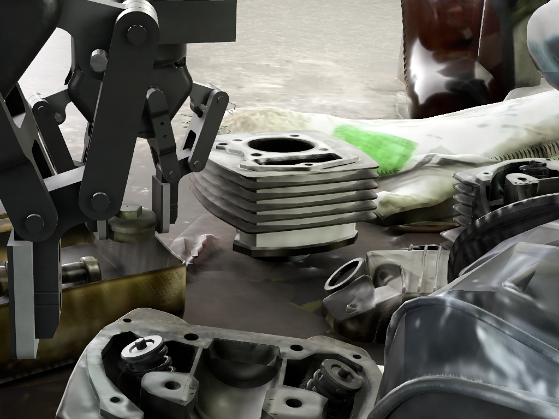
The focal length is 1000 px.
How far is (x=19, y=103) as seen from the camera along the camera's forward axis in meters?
0.29

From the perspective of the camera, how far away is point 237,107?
1.39 meters

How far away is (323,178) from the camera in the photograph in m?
0.80

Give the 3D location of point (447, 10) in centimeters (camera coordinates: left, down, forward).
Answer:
(-20.9, -24.9, 124.7)

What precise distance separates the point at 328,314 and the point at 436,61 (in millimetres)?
593

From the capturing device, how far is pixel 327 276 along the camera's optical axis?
0.84 m

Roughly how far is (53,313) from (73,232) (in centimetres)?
58.0

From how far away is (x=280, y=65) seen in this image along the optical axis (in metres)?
1.67

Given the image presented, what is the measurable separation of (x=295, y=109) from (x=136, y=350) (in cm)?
90.0

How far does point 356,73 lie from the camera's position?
5.332 feet

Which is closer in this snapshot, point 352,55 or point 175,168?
point 175,168

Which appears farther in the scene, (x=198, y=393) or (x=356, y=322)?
(x=356, y=322)

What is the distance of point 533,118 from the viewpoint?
102.1cm

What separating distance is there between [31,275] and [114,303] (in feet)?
1.30

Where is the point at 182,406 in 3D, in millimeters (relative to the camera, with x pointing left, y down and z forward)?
(46, 92, 468)

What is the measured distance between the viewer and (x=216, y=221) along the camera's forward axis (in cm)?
95.4

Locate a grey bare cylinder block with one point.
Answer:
(288,208)

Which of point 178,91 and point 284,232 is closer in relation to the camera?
point 178,91
